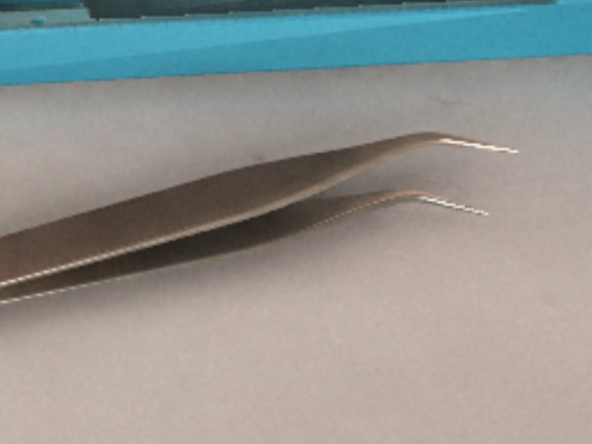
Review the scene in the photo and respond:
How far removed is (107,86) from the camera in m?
0.144

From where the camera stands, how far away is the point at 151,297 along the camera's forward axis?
0.330 feet

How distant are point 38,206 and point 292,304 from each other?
0.044 meters

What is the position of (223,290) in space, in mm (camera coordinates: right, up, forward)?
(-11, -10, 104)

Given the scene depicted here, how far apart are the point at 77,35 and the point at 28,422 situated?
0.276ft

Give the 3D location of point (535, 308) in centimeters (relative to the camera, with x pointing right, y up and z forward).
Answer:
(3.2, -1.3, 11.2)

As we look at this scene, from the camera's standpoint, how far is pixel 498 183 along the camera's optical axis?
13.6 cm

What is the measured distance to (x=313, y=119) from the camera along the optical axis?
0.474ft

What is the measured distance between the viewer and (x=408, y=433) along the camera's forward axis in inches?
3.55

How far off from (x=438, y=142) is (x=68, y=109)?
2.62 inches

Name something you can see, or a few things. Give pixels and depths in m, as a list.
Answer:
- metal tweezers [142,237]: 0.098 m

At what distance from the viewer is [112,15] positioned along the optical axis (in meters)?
0.163

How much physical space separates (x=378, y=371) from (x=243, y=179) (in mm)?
34

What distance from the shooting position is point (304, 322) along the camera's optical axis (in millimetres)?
102

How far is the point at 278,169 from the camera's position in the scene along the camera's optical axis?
0.363 feet
